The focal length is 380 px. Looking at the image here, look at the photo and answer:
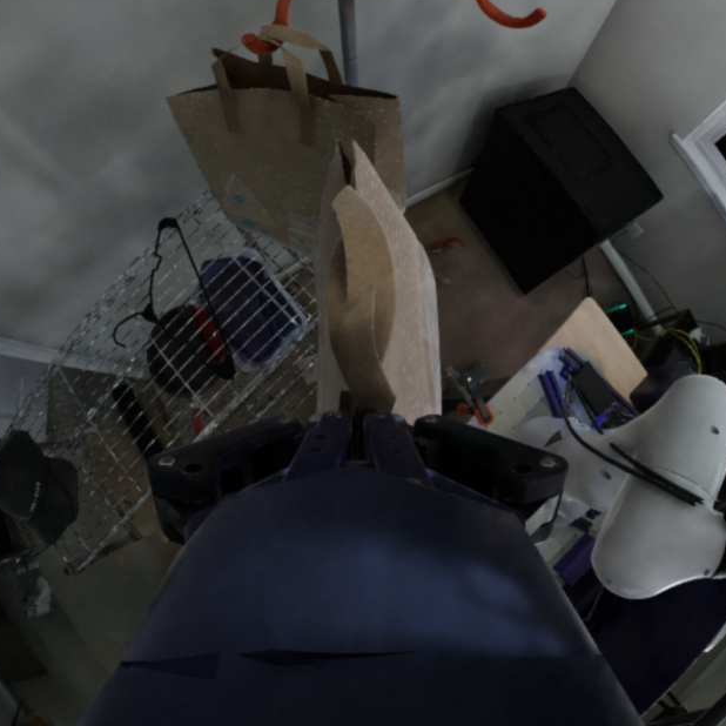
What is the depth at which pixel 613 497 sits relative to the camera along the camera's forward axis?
38.5 cm

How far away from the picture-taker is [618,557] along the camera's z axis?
0.27 metres

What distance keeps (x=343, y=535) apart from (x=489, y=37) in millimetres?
1345

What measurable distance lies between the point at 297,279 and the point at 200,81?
1179 mm

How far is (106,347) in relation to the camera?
1196mm

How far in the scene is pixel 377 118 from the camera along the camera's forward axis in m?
0.38

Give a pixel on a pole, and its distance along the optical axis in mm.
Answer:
[349,0], 419 mm

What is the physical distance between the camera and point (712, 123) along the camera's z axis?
30.88 inches

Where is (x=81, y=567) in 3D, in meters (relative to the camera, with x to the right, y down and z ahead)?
(-0.674, 0.496, 0.634)

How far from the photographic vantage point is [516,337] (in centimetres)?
169.6

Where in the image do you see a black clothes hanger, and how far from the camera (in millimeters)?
(229, 370), 674 millimeters

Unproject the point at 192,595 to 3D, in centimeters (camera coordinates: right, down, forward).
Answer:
(-1.9, 2.6, 3.3)

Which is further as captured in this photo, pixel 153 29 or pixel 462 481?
pixel 153 29

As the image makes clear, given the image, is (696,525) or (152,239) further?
(152,239)

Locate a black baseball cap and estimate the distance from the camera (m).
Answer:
(19, 455), 0.553 m

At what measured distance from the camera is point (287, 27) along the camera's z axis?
11.15 inches

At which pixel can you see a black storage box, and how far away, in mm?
[576,169], 1061 mm

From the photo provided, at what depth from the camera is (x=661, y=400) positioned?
328mm

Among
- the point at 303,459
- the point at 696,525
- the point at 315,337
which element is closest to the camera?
the point at 303,459

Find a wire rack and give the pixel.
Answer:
(249, 240)

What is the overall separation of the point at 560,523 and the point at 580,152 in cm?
124.9

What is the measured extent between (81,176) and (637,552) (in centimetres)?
106.0
